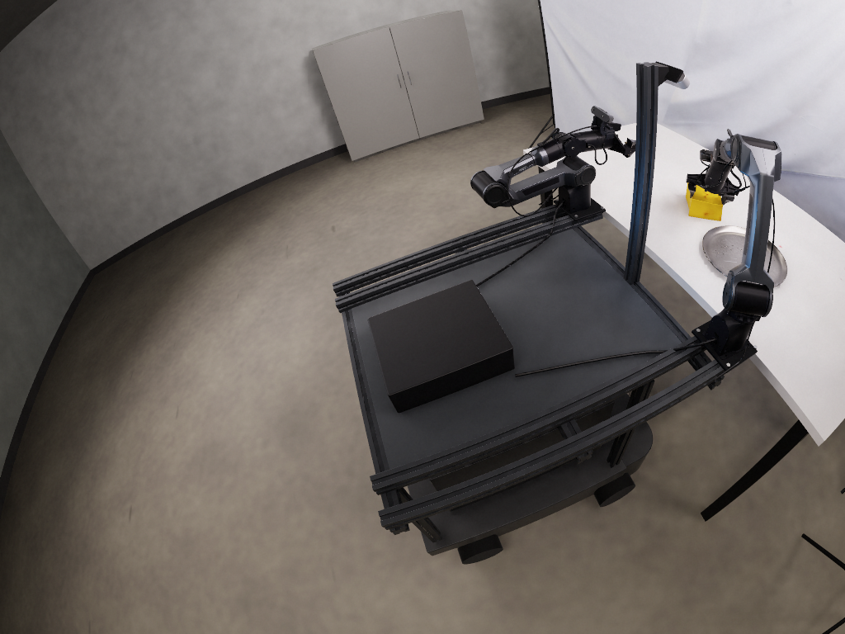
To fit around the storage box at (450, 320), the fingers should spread 259 mm.
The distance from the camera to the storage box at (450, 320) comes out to 855 mm.
